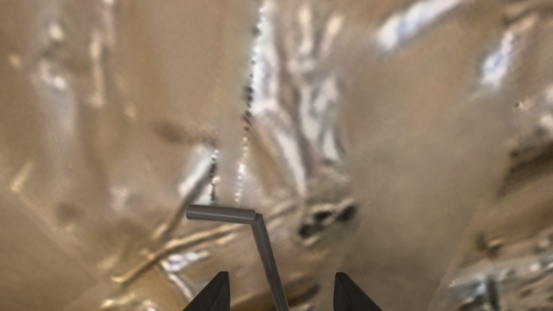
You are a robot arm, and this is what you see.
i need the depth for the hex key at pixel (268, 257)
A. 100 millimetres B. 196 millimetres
A.

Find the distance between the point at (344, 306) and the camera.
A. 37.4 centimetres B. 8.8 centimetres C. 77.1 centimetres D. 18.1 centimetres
B.

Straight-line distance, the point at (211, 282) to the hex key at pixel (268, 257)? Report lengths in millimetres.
19 millimetres

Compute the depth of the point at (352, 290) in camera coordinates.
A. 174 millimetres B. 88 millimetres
B.

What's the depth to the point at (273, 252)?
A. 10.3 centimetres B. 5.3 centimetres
A.

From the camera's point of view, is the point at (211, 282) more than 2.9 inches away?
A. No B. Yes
B.

